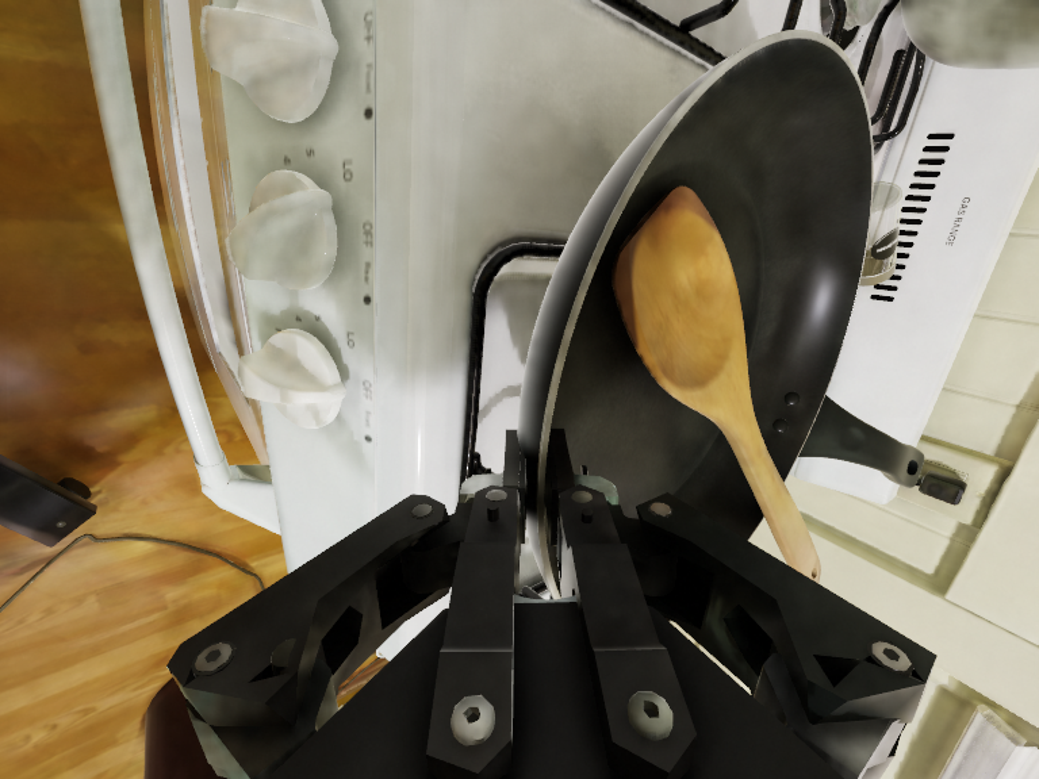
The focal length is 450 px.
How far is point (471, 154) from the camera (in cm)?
18.3
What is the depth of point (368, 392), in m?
0.224
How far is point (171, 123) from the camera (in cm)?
48.1
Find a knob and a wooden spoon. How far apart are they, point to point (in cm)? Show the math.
Knob: pixel (261, 48), depth ~ 16.6 cm
Wooden spoon: pixel (698, 284), depth ~ 21.2 cm
Gap in the image plane ~ 19.4 cm
Depth gap = 21.2 - 16.6 = 4.6 cm
Distance = sqrt(gap in the image plane**2 + depth gap**2) = sqrt(19.4**2 + 4.6**2) = 19.9 cm
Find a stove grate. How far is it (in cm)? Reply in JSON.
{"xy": [717, 10], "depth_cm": 21.7}
